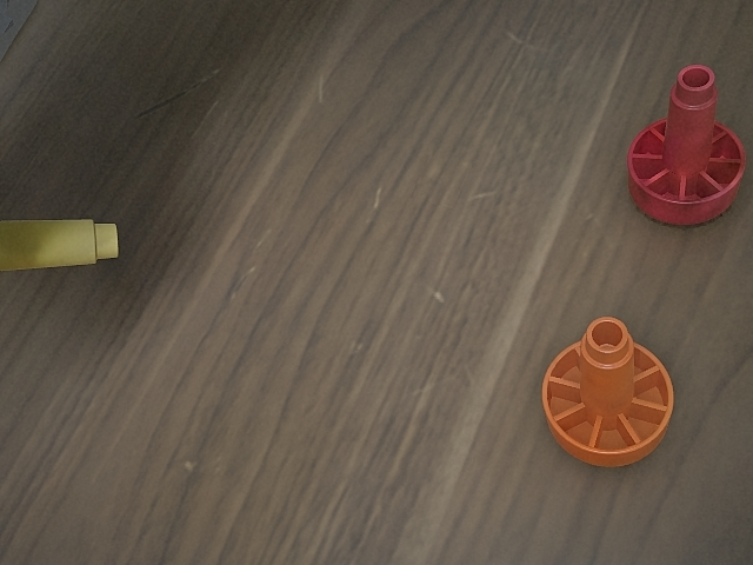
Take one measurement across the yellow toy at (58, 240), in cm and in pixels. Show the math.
Actual size ~ 1.2 cm
Endpoints: (58, 220), (58, 266)
Size in pixels = 266 - 220 = 46 px
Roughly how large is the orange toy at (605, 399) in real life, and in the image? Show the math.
Actual size ~ 3.5 cm
Endpoints: (560, 352), (653, 448)
Size in pixels = sqrt((653 - 560)**2 + (448 - 352)**2) = 134 px
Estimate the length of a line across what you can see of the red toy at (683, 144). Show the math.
Actual size ~ 3.3 cm
Endpoints: (652, 123), (739, 183)
Size in pixels = sqrt((739 - 652)**2 + (183 - 123)**2) = 106 px
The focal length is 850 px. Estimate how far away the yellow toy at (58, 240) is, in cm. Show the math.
Distance from the camera = focal length * actual size / size in pixels = 850 * 1.2 / 46 = 22.2 cm
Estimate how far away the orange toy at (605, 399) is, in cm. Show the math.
Distance from the camera = focal length * actual size / size in pixels = 850 * 3.5 / 134 = 22.2 cm
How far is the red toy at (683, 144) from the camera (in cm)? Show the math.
Distance from the camera = focal length * actual size / size in pixels = 850 * 3.3 / 106 = 26.5 cm
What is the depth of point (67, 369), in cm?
28.9
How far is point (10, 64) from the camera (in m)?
0.380
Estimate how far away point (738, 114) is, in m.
0.280
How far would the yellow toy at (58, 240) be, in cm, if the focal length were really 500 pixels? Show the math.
Distance from the camera = focal length * actual size / size in pixels = 500 * 1.2 / 46 = 13.0 cm
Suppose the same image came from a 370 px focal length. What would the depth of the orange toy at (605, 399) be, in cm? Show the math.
Distance from the camera = focal length * actual size / size in pixels = 370 * 3.5 / 134 = 9.7 cm
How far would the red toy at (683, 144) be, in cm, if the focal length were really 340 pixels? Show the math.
Distance from the camera = focal length * actual size / size in pixels = 340 * 3.3 / 106 = 10.6 cm
